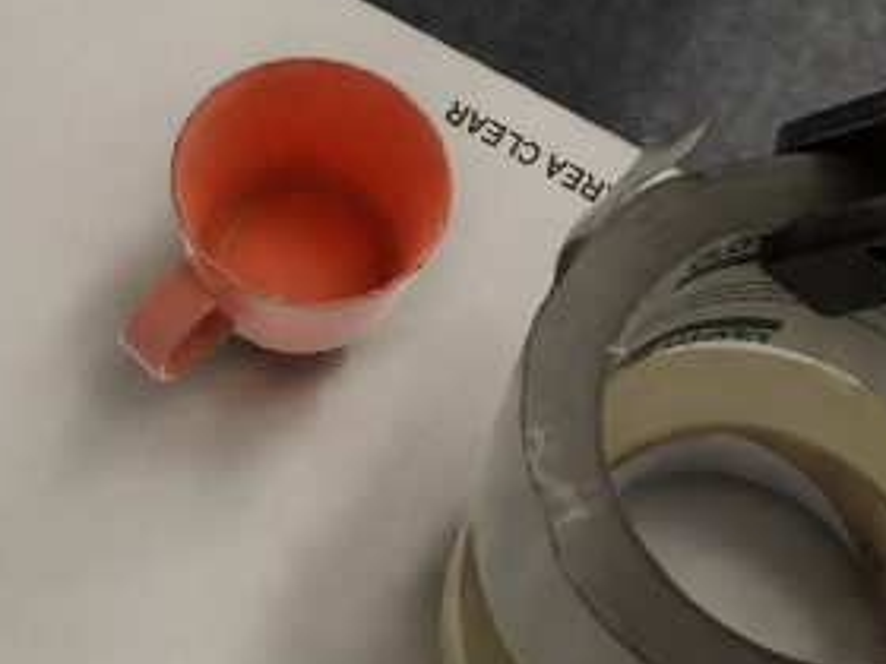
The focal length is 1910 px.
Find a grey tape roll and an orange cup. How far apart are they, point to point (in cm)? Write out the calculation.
Grey tape roll: pixel (533, 513), depth ≈ 30.1 cm
Orange cup: pixel (324, 235), depth ≈ 43.1 cm
Offset across the image ≈ 6.3 cm
Depth offset = 43.1 - 30.1 = 13.0 cm
Total distance = sqrt(offset across the image^2 + depth offset^2) = sqrt(6.3^2 + 13.0^2) = 14.4 cm
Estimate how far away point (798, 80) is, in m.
1.314
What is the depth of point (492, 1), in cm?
132.1
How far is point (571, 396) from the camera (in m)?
0.302
